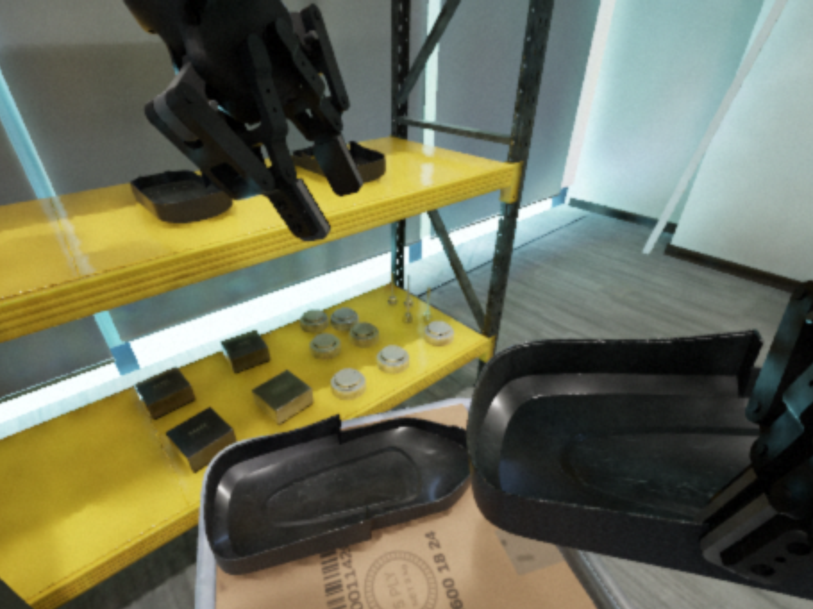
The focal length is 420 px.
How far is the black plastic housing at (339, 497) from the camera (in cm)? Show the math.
Physical size: about 14.8 cm
Edge pixels: (318, 421), (353, 544)
Size in pixels = sqrt((353 - 318)^2 + (544 - 421)^2) = 128 px
Depth = focal length * physical size / size in pixels = 420 * 14.8 / 128 = 48.6 cm
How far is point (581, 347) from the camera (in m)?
0.289
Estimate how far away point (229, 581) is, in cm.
40.8
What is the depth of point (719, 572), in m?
0.170
